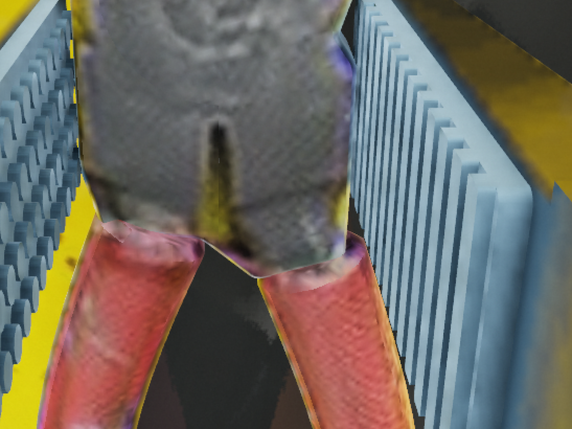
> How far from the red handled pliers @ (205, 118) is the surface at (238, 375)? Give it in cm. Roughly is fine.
8 cm
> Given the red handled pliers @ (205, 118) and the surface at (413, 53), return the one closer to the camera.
the surface at (413, 53)
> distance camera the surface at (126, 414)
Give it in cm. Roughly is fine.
13 cm
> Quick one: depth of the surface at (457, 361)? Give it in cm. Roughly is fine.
6 cm
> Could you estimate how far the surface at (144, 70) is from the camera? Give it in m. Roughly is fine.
0.11 m
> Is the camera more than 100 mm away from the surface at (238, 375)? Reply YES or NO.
YES
